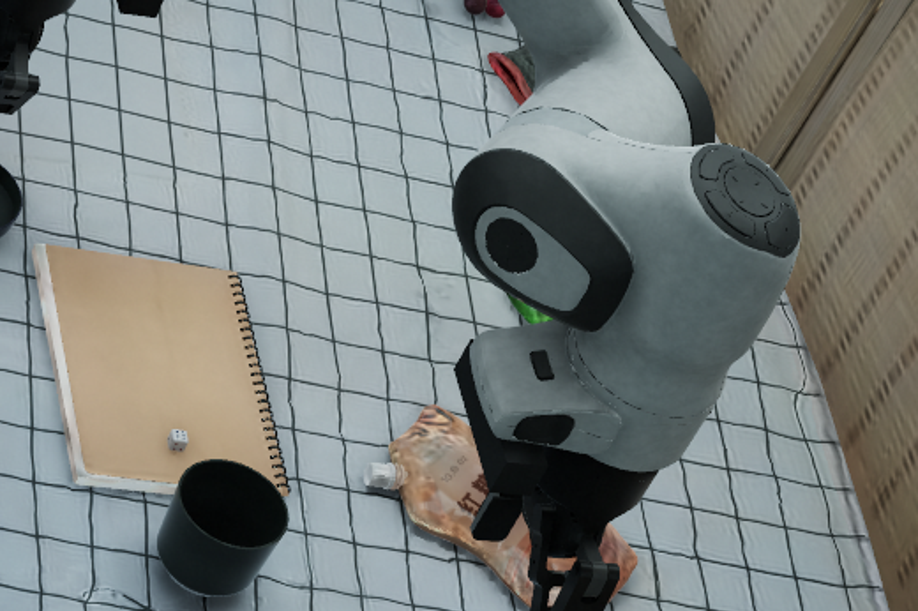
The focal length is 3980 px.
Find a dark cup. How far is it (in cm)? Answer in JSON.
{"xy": [239, 516], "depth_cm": 258.6}
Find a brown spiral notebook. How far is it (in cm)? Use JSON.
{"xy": [136, 341], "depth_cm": 268.8}
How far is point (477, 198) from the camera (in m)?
2.107
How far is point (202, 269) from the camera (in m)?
2.762
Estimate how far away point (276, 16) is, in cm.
299.8
